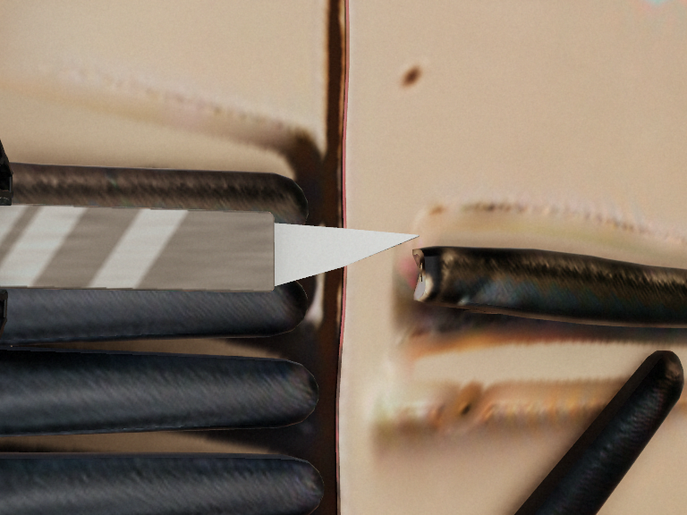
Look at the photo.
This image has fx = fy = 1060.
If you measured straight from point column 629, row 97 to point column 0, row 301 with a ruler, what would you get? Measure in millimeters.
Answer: That's roughly 339 millimeters.
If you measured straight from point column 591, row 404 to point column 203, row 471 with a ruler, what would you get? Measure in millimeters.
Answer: That's roughly 178 millimeters.
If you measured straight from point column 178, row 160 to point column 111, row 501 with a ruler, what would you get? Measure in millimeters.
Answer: That's roughly 107 millimeters.
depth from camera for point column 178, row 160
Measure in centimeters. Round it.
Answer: Estimated at 33 centimeters.
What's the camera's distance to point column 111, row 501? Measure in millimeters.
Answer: It's roughly 292 millimeters from the lens.
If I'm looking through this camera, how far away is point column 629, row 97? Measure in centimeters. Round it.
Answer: Somewhere near 46 centimeters.
